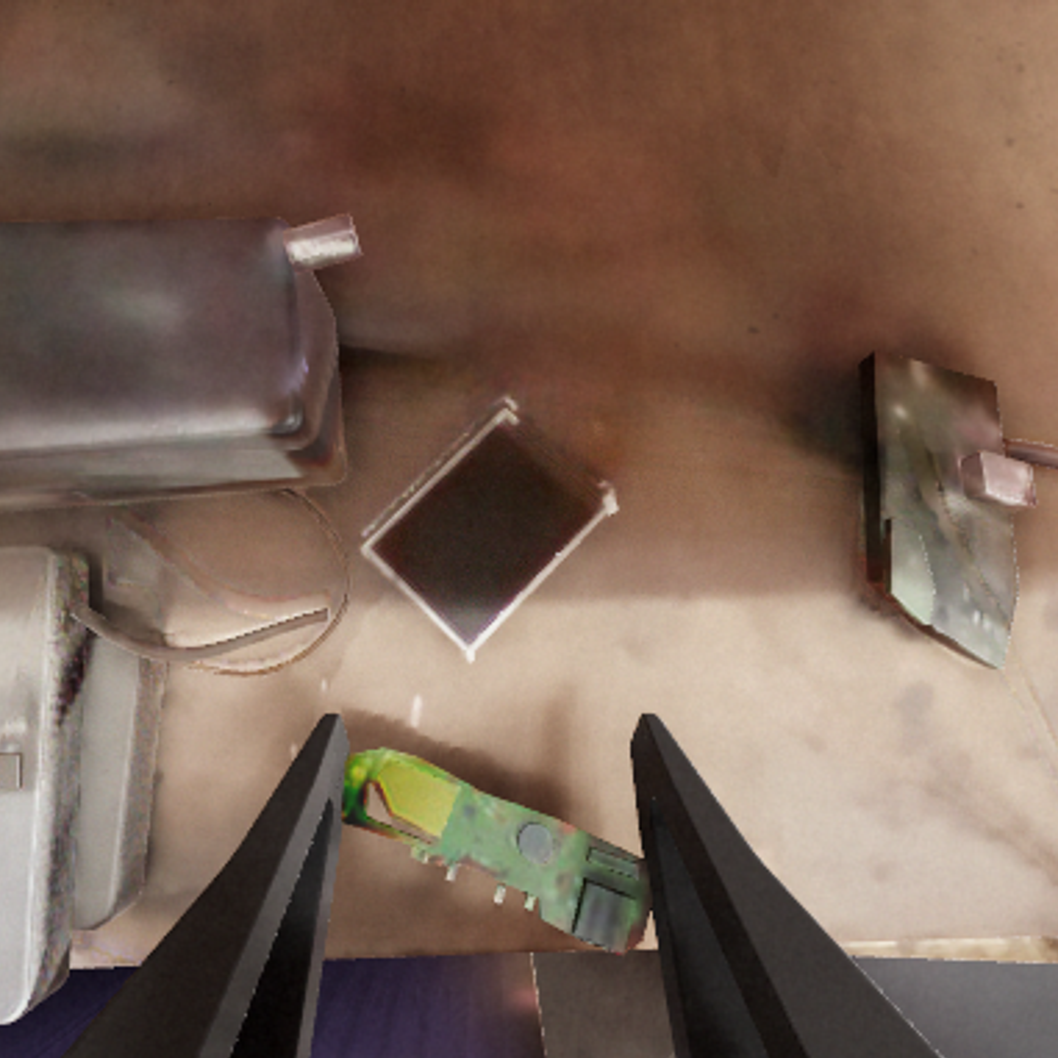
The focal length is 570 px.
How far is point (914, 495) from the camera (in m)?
0.151
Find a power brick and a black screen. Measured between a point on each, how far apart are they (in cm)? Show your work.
Power brick: at (206, 312), depth ≈ 12.9 cm
Black screen: at (490, 526), depth ≈ 15.7 cm
Gap across the image ≈ 8.1 cm
Depth gap = 15.7 - 12.9 = 2.8 cm
Straight-line distance = √(gap across the image² + depth gap²) = √(8.1² + 2.8²) = 8.6 cm
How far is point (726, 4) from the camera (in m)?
0.195
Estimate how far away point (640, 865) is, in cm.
11.0
